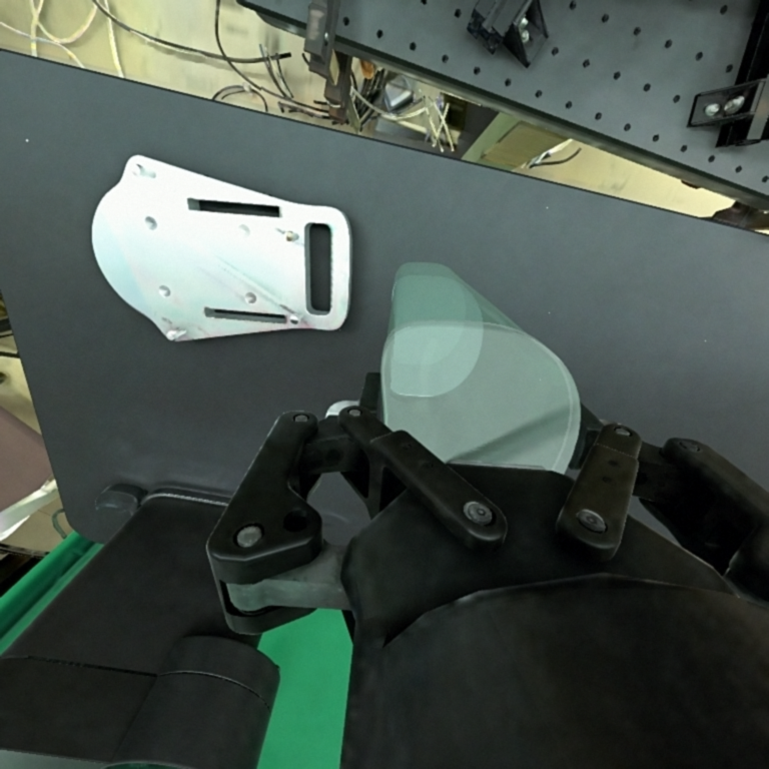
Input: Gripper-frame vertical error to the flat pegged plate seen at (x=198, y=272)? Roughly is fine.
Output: up: 3 cm
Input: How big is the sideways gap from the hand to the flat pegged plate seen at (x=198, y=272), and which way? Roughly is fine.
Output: left: 26 cm
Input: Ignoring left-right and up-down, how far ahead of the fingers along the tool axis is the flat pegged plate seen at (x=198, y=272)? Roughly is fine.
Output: roughly 22 cm
